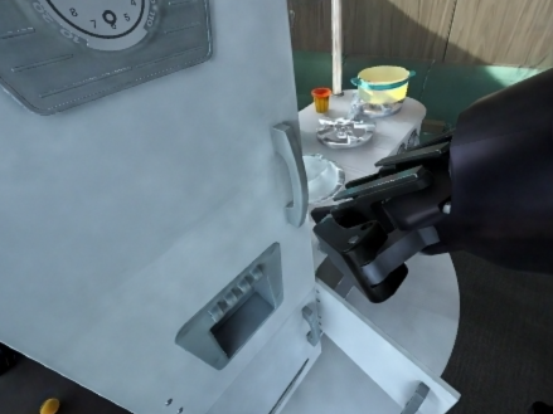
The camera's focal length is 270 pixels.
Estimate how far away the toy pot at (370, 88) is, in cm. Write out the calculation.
Real size ≈ 12.1 cm
Edge pixels: (355, 84), (406, 84)
Apparent size = 406 - 355 = 51 px
Distance = focal length · real size / apparent size = 270 · 12.1 / 51 = 64.1 cm
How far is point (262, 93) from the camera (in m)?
0.219
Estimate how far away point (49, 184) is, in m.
0.137
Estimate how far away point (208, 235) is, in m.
0.230
